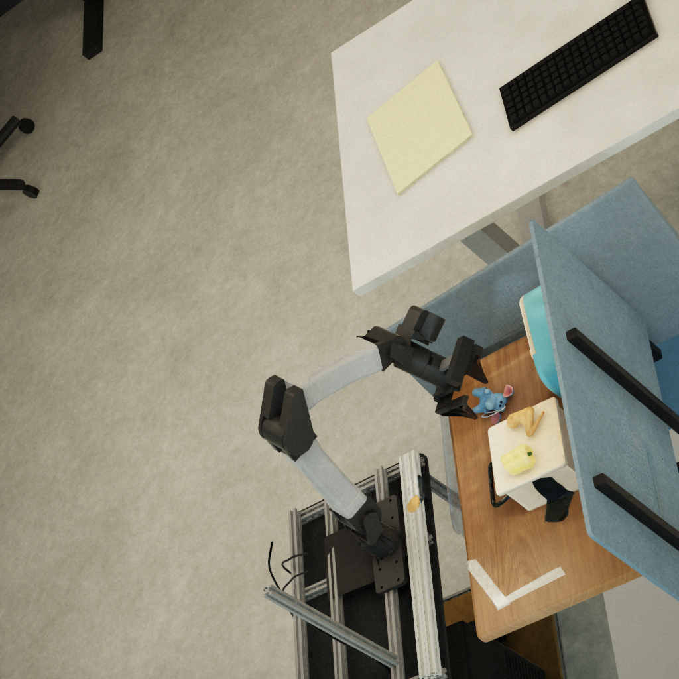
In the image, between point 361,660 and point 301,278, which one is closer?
point 361,660

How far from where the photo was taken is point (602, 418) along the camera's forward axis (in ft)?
9.959

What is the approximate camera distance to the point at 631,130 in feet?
11.348

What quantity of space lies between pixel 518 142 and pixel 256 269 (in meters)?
1.717

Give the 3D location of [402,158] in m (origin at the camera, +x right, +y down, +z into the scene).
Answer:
(0.137, -0.397, 3.863)

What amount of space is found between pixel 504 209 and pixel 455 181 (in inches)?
6.68

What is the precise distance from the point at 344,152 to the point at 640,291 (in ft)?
2.922

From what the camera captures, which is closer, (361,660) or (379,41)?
(361,660)

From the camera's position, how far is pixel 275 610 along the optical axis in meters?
4.521

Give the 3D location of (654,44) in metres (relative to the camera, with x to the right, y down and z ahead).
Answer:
(0.631, -0.590, 3.530)

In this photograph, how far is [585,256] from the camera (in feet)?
11.106

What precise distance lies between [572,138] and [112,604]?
6.947 ft

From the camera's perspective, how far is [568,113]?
3598mm

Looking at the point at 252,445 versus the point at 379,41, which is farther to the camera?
the point at 252,445

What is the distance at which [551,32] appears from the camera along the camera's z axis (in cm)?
375.2

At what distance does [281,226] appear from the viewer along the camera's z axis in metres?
5.267

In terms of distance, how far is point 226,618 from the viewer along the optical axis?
462.3 cm
